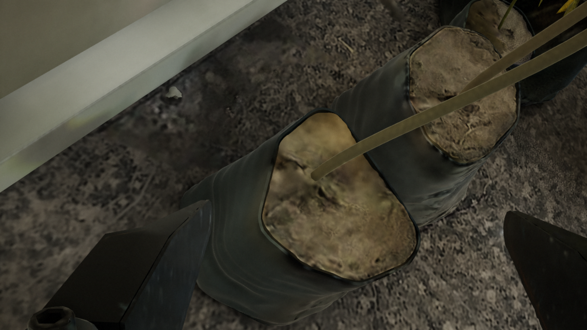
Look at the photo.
1. If you measured straight from the spot at (271, 283) to the plant bag near (294, 253) with a ruler, what would you get?
[A] 4.2 cm
[B] 7.4 cm
A
2. Work out how far the plant bag near (294, 253) is from the camera's viewpoint.
[A] 53.9 cm
[B] 99.2 cm
[C] 29.3 cm
C
3. quick q: the spot at (271, 283) farther from cam than the spot at (168, 34)?
[A] No
[B] Yes
A
4. What distance is the spot at (487, 53) from the camera at?
[A] 7.4 cm
[B] 41.0 cm
[C] 13.0 cm
[D] 23.1 cm
B
5. How much distance lies between the spot at (396, 84) and the spot at (71, 81), point to point?
[A] 52.4 cm
[B] 21.2 cm
[C] 33.3 cm
B
6. The spot at (180, 306) or the spot at (396, 84), farther from camera?
[A] the spot at (396, 84)
[B] the spot at (180, 306)
A
7. How far away from the viewer does the spot at (197, 51) sit?
[A] 8.3 cm
[B] 44.4 cm
[C] 25.4 cm
[D] 14.5 cm
B
8. Based on this photo, what's the distance between the spot at (197, 51) and the spot at (487, 53)?
[A] 61.5 cm
[B] 21.5 cm
[C] 43.3 cm
[D] 30.5 cm
B
